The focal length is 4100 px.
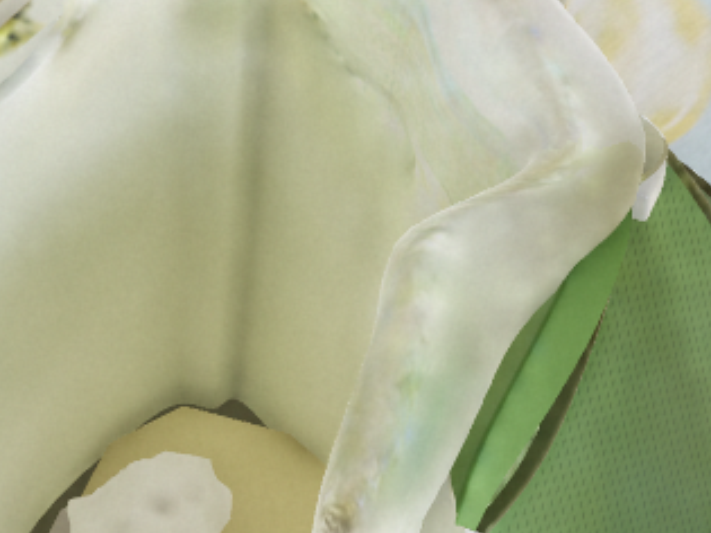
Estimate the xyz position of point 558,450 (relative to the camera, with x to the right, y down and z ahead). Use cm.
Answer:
(5.5, 5.0, 111.2)

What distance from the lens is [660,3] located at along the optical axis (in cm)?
144.8

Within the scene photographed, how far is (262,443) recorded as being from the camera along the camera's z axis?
1.312 meters

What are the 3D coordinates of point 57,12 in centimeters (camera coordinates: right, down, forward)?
(-8.5, -7.3, 117.5)

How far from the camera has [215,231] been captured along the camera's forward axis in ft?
4.186

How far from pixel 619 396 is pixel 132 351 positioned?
0.679 ft

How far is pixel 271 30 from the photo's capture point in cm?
122.1

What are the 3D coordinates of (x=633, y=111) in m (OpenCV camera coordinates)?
(0.075, -0.042, 1.107)

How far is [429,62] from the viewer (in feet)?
3.762

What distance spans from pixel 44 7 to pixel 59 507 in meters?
0.202

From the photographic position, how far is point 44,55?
117.1 cm

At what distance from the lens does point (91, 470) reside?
1318 millimetres

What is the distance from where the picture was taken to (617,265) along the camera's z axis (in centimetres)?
109.8

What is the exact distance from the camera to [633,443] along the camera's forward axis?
45.95 inches

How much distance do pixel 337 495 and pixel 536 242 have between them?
93 millimetres

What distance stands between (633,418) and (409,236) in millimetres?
121
